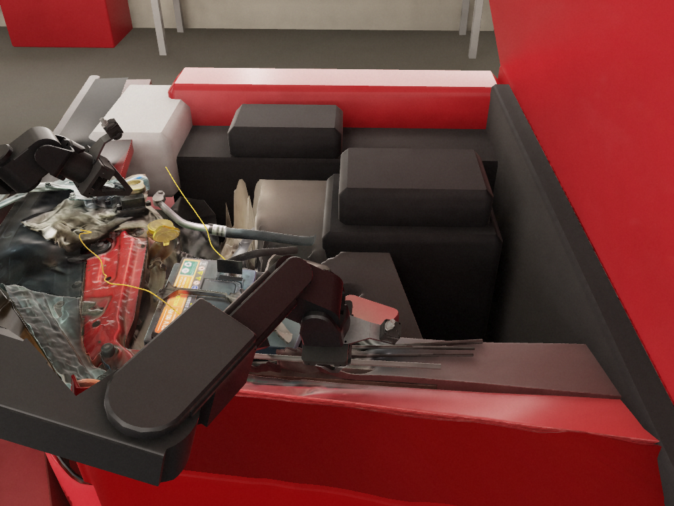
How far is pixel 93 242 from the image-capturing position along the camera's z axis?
132.6 centimetres

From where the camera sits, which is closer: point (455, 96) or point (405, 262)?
point (405, 262)

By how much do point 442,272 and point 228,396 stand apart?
950 mm

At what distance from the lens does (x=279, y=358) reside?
100.0 centimetres

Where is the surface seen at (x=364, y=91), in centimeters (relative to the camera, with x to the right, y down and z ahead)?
(8.2, -48.7, 190.2)

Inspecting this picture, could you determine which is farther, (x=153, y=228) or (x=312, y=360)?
(x=153, y=228)

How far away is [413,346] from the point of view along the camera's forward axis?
105.3 centimetres

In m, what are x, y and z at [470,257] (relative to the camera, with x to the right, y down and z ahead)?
(0.326, 0.012, 1.534)

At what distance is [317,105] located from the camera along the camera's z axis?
187.3 centimetres

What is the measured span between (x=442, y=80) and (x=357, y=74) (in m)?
0.264

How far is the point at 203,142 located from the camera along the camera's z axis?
187.3 cm

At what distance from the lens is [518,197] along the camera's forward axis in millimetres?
1542

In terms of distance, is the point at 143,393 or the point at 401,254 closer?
the point at 143,393

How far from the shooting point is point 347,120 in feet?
6.380

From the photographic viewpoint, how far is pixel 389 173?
1555 millimetres

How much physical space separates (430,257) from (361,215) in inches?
7.75

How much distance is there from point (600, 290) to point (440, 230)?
50.0 centimetres
